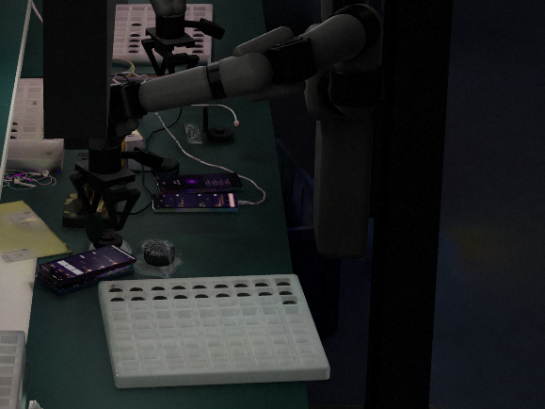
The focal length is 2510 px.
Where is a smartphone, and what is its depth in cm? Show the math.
Position in the image: (167, 185)
Endpoints: (156, 185), (240, 181)
Apparent size = √((240 - 156)² + (185 - 181)²) = 84 px
True size ≈ 16.3 cm
Depth = focal length × true size / apparent size = 2510 × 16.3 / 84 = 487.1 cm
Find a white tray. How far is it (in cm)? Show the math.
Position in the image: (222, 351)
Endpoints: (105, 335), (315, 326)
Apparent size = √((315 - 105)² + (335 - 326)²) = 210 px
True size ≈ 35.0 cm
Depth = focal length × true size / apparent size = 2510 × 35.0 / 210 = 418.3 cm
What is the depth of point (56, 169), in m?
4.809
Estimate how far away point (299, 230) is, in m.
5.708
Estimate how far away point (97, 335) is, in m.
4.183
